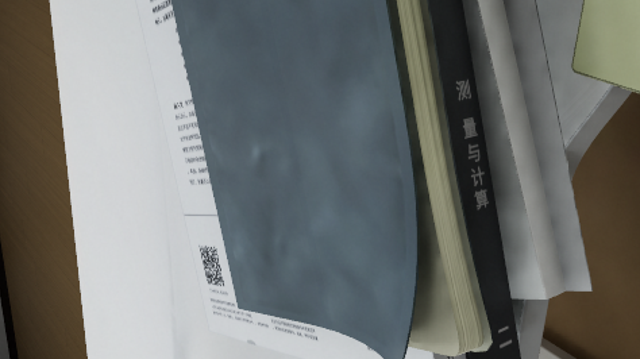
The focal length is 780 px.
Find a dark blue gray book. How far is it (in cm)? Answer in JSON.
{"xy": [290, 184], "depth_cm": 28.6}
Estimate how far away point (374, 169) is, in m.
0.24
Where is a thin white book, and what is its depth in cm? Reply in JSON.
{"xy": [550, 239], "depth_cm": 27.3}
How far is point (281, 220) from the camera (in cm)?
29.9
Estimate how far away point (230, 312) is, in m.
0.39
